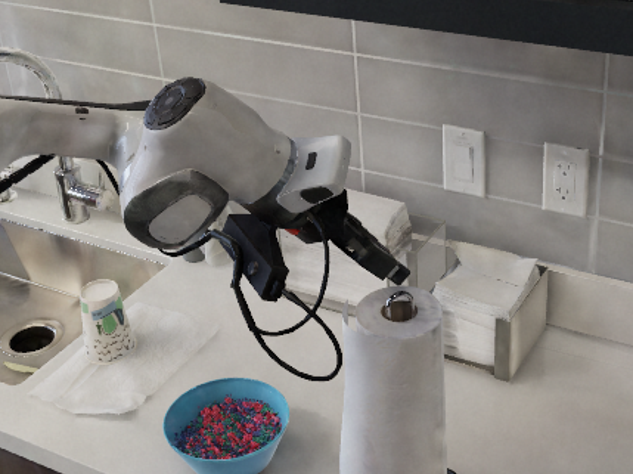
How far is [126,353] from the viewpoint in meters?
1.75

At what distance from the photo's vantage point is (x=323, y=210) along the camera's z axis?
3.759ft

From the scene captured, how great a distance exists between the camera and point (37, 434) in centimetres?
160.6

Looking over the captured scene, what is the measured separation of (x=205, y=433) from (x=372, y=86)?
0.60m

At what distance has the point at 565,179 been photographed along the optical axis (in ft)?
5.28

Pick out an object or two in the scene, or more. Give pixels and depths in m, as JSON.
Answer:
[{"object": "white paper towel roll", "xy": [376, 424], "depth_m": 1.272}, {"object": "faucet", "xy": [27, 59], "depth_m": 1.958}, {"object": "paper cup", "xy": [112, 331], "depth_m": 1.718}]

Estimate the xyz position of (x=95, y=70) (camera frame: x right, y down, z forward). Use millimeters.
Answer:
(-414, -312, 2028)

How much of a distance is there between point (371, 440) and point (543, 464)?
1.031 feet

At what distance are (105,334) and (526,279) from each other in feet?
2.16

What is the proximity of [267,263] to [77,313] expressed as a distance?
1.16m

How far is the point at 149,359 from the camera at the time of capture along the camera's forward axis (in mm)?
1740

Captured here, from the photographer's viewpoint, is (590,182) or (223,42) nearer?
(590,182)

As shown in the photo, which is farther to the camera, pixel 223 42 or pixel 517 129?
pixel 223 42

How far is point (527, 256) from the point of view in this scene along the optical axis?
1.72 metres

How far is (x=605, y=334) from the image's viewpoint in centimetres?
169.6

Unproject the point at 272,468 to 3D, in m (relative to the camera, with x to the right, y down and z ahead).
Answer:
(-0.061, 0.321, 1.507)

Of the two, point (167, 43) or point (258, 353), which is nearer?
point (258, 353)

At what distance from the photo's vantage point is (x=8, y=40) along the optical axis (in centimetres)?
211.5
